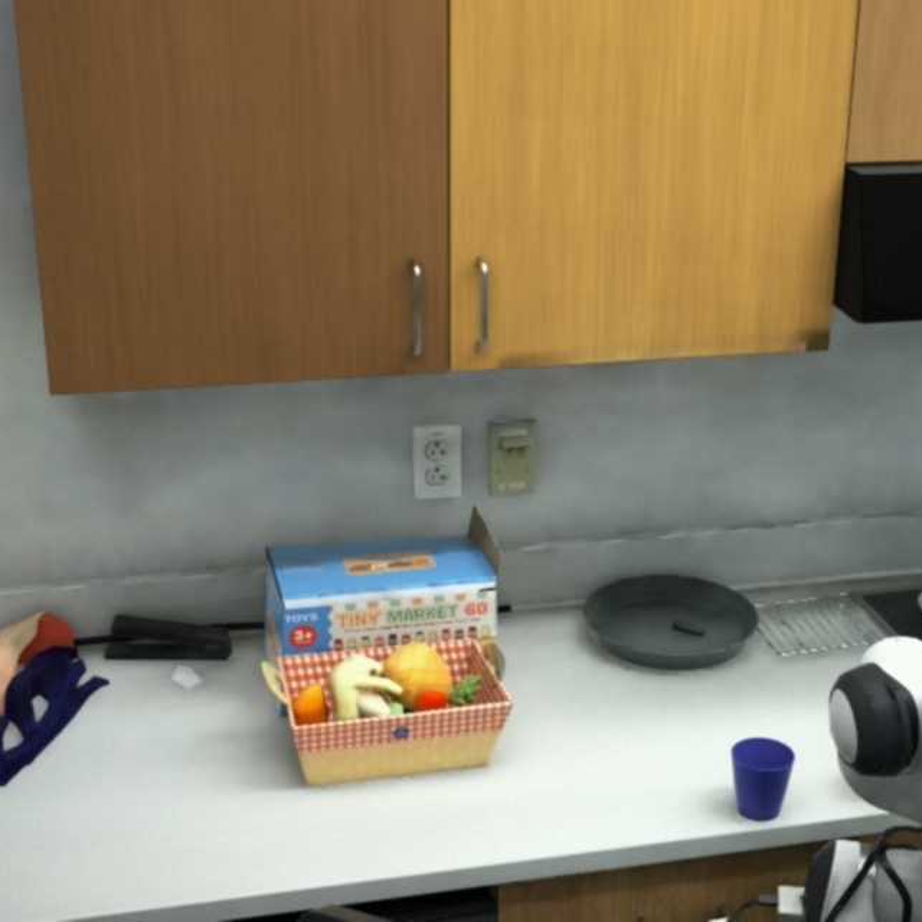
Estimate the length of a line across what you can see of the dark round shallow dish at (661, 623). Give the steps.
Actual size: about 24.9 cm
Endpoints: (586, 623), (758, 623)
Size in pixels = 758 - 586 = 172 px
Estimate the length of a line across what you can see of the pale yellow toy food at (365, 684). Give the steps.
Actual size: about 7.7 cm
Endpoints: (329, 689), (393, 682)
Size in pixels = sqrt((393 - 329)^2 + (689 - 682)^2) = 64 px
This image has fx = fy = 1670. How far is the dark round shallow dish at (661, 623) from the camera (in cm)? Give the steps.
Distance from the camera = focal length * actual size / size in pixels = 1670 * 24.9 / 172 = 241.8 cm
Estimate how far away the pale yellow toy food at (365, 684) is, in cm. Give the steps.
Distance from the camera = focal length * actual size / size in pixels = 1670 * 7.7 / 64 = 200.9 cm
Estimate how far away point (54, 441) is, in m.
2.244
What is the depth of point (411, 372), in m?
1.956
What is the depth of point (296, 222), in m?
1.858
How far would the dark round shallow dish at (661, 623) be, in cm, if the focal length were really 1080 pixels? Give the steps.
Distance from the camera = focal length * actual size / size in pixels = 1080 * 24.9 / 172 = 156.3 cm
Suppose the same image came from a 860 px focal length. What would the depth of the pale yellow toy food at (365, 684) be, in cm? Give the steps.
Distance from the camera = focal length * actual size / size in pixels = 860 * 7.7 / 64 = 103.5 cm
